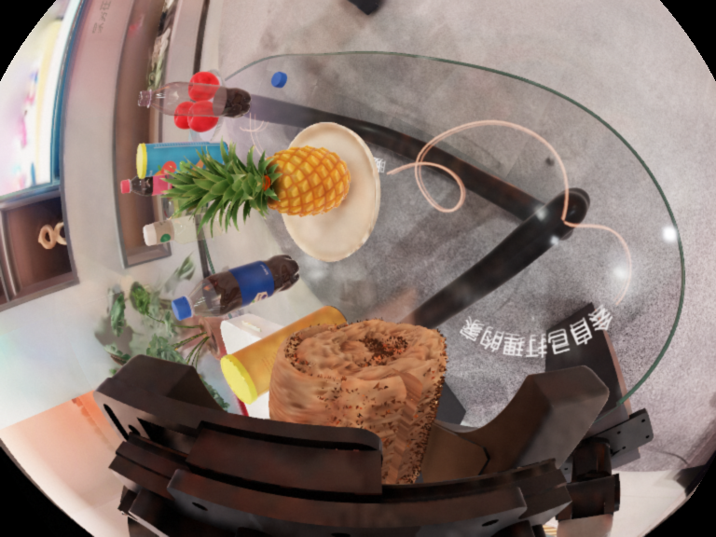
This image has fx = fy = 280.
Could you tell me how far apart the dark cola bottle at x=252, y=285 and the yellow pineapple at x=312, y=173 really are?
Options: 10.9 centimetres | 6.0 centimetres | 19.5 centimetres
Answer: 19.5 centimetres
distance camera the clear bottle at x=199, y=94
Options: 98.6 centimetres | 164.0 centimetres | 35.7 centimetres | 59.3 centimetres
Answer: 35.7 centimetres
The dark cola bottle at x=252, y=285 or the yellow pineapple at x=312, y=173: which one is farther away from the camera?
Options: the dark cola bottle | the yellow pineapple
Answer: the dark cola bottle
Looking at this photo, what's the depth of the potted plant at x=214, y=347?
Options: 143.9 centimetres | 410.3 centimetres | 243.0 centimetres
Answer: 143.9 centimetres
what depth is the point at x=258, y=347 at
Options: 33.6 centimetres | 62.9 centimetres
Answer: 33.6 centimetres
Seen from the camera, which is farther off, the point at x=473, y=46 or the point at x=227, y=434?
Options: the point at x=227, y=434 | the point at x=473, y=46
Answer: the point at x=473, y=46
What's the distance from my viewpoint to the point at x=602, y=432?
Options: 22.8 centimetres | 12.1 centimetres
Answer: 22.8 centimetres
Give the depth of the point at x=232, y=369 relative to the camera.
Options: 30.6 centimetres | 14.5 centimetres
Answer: 30.6 centimetres
